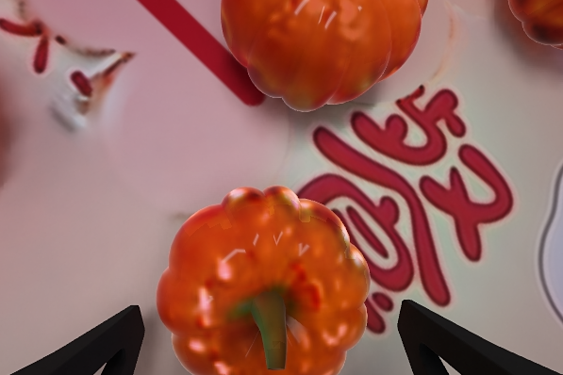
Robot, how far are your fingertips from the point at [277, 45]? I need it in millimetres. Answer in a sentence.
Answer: The point at [277, 45] is located 100 millimeters from the end effector's fingertips.
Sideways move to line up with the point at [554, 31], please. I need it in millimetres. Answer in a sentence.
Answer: In the left-right direction, the point at [554, 31] is displaced from the claw by 151 millimeters to the right.
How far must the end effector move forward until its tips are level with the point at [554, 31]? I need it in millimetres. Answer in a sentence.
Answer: To be level with the point at [554, 31], the gripper must still advance 89 millimeters.
